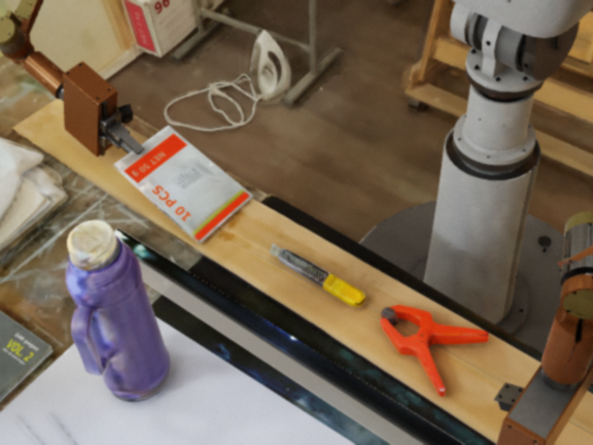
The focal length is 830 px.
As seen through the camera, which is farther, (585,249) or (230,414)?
(230,414)

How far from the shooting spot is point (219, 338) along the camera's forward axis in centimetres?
123.3

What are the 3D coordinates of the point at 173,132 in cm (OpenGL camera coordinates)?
(-21.4, 15.7, -144.4)

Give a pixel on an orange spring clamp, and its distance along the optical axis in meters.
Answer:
(421, 318), 1.207 meters

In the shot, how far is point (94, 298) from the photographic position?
0.98 metres

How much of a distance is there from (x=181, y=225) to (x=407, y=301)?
15.12 inches

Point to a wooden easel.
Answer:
(577, 101)

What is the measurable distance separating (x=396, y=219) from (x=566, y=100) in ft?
2.43

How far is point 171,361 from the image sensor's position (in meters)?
1.21

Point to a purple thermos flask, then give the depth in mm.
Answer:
[107, 311], 1008 mm

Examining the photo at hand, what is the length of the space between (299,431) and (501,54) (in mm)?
613

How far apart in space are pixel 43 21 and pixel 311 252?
1628 mm

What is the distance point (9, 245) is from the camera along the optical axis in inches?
53.36

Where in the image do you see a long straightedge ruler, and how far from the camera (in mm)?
[179, 287], 1295 mm

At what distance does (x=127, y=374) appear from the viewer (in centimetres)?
110.7

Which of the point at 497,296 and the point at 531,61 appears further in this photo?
the point at 497,296

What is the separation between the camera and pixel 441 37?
8.165 feet

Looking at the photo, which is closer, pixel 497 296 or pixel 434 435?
pixel 434 435

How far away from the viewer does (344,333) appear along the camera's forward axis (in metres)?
1.22

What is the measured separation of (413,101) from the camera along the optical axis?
2635 millimetres

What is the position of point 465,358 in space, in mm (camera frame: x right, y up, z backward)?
(240, -194, -1185)
